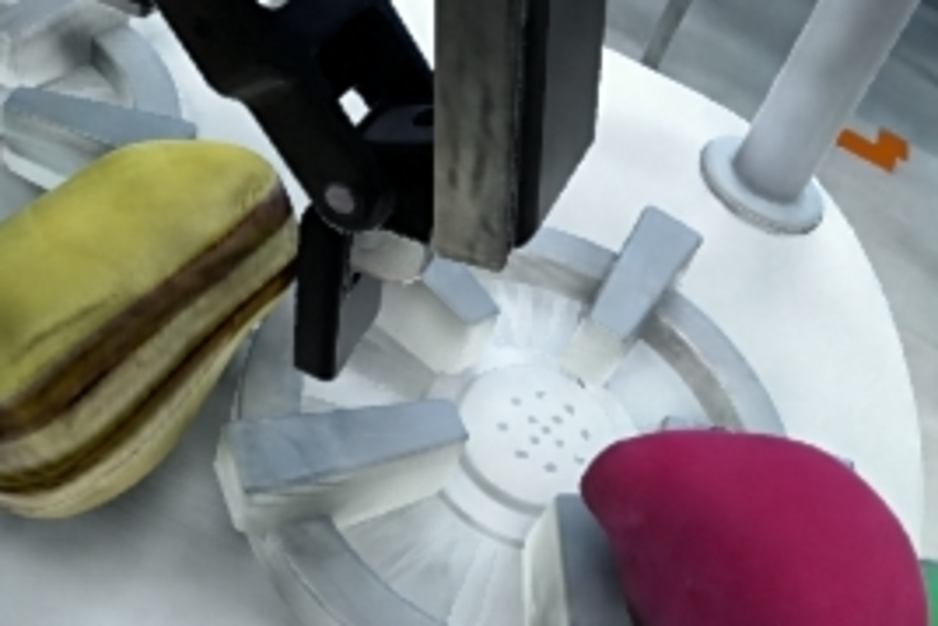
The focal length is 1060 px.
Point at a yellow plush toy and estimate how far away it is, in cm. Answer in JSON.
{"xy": [120, 326], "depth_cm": 17.8}
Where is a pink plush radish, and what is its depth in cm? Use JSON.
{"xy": [824, 561], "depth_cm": 15.8}
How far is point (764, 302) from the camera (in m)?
0.286
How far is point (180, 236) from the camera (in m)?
0.190
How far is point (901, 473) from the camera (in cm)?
25.6
